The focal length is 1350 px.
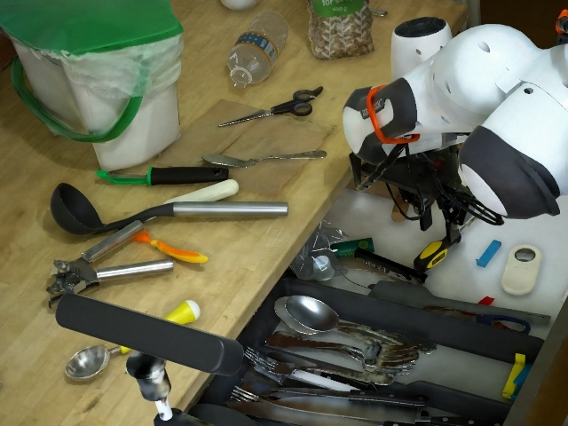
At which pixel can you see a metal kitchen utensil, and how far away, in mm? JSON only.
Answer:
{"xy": [83, 283], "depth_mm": 1753}

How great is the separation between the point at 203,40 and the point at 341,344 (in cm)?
61.7

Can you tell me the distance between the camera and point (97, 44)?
5.956 feet

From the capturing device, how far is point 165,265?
1785 millimetres

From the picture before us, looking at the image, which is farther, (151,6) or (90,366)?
(151,6)

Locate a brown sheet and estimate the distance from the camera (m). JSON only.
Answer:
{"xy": [260, 143], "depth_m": 1.986}

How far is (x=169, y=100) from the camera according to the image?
1.964m

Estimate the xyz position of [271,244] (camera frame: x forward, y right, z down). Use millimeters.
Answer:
(1815, -17, 42)

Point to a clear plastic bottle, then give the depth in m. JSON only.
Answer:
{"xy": [254, 53], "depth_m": 2.064}

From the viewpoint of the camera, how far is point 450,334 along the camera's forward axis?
73.67 inches

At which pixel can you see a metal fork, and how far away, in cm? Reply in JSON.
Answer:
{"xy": [278, 340], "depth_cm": 191.8}

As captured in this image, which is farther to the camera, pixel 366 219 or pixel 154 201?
pixel 366 219

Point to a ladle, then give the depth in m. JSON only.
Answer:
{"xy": [82, 216], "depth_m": 1.904}

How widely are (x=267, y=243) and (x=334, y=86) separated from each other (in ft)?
1.191

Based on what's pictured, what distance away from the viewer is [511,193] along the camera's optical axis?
4.272 feet

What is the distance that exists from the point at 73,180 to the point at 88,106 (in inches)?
5.68

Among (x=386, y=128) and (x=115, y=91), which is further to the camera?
(x=115, y=91)

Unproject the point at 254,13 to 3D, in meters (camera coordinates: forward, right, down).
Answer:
(2.269, -0.050, -0.334)

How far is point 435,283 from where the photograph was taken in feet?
6.546

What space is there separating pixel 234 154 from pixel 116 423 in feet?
1.681

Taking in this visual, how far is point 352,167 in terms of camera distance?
1.823 metres

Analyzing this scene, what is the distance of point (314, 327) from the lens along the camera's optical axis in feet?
6.302
